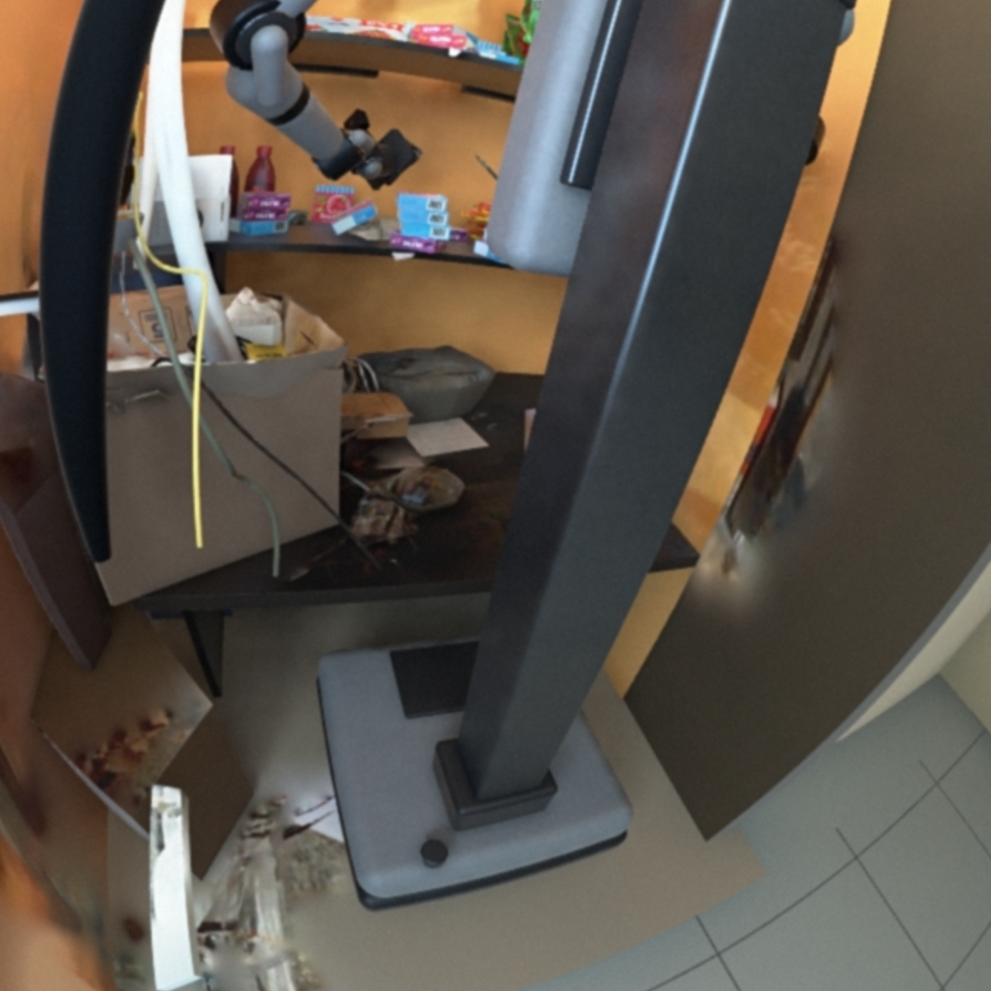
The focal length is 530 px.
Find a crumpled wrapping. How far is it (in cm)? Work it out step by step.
Pixel: (413, 482)
Endpoints: (389, 493), (461, 482)
Size in the image = √((461 - 389)² + (493 - 482)²) = 73 px
Physical size ≈ 12.6 cm
Distance = focal length × physical size / size in the image = 530 × 12.6 / 73 = 91.5 cm
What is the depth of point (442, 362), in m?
1.112
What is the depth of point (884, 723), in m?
1.267
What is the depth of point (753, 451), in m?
0.842
